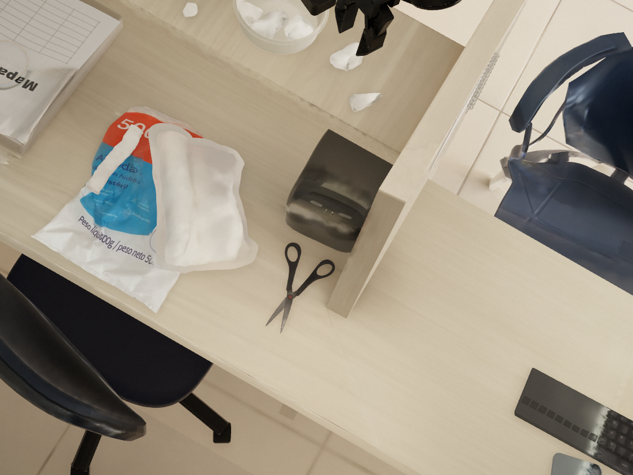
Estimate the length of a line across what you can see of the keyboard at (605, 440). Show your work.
True span ≈ 9.5 cm
Edge pixels: (595, 459), (620, 414)
Apparent span = √((620 − 595)² + (459 − 414)²) = 51 px
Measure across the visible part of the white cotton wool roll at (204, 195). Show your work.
True span ≈ 14.4 cm
Edge pixels: (156, 199), (238, 193)
Apparent span = √((238 − 156)² + (199 − 193)²) = 82 px
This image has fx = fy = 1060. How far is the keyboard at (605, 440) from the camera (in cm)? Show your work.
Distance from the camera = focal length × true span ÷ apparent span = 1060 × 9.5 ÷ 51 = 197.5 cm
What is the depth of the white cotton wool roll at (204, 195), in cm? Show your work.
Distance from the camera = focal length × true span ÷ apparent span = 1060 × 14.4 ÷ 82 = 186.1 cm
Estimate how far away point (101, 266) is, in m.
1.784
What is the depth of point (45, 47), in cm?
190.7
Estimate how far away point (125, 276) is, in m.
1.796
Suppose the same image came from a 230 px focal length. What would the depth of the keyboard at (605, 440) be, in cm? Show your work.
Distance from the camera = focal length × true span ÷ apparent span = 230 × 9.5 ÷ 51 = 42.8 cm
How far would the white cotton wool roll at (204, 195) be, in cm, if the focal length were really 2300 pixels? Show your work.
Distance from the camera = focal length × true span ÷ apparent span = 2300 × 14.4 ÷ 82 = 403.9 cm
